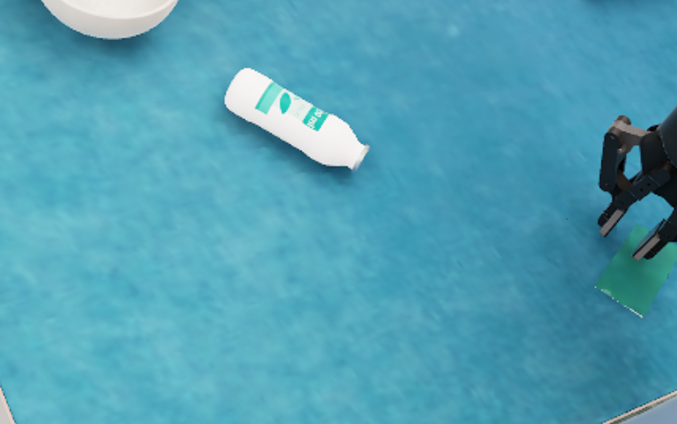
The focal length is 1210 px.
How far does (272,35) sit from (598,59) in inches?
12.47

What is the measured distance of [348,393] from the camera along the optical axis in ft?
2.815

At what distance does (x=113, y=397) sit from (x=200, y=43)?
0.329 m

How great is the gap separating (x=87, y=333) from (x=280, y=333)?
138 millimetres

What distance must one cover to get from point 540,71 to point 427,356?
0.332 metres

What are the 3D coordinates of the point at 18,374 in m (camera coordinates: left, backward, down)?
(0.211, -0.791, 0.107)

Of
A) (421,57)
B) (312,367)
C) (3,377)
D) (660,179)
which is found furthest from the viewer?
(421,57)

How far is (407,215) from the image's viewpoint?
0.963 m

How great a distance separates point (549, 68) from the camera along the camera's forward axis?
3.630ft

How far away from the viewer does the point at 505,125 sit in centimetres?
105.0

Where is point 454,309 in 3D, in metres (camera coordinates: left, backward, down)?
(-0.089, -0.926, 0.074)

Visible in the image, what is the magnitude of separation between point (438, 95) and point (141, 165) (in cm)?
27.8

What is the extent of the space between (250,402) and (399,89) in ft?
1.091

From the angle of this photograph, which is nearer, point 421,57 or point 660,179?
point 660,179

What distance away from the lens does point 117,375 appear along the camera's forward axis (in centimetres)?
81.2

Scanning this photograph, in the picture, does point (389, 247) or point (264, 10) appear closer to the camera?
point (389, 247)

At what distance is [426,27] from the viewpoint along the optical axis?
3.569 feet

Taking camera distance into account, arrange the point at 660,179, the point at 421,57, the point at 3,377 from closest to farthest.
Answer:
the point at 3,377 → the point at 660,179 → the point at 421,57

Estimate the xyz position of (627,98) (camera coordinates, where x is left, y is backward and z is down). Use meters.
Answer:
(-0.265, -1.115, -0.104)

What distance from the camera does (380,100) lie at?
3.355 ft

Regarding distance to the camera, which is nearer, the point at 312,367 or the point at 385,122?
the point at 312,367

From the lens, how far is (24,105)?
0.911 m

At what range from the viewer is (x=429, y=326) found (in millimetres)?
910
